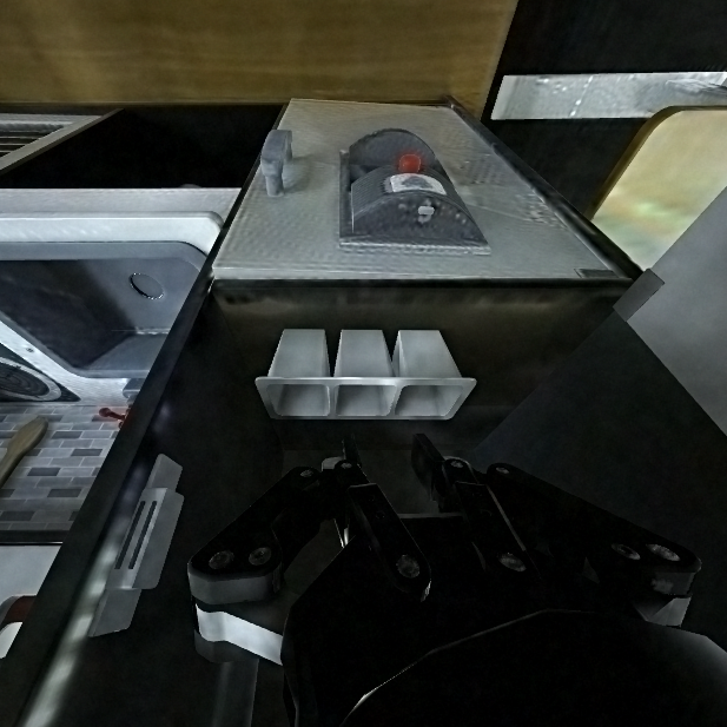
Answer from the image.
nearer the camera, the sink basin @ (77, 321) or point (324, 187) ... point (324, 187)
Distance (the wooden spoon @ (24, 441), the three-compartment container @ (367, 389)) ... 0.527m
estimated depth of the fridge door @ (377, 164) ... 0.321m
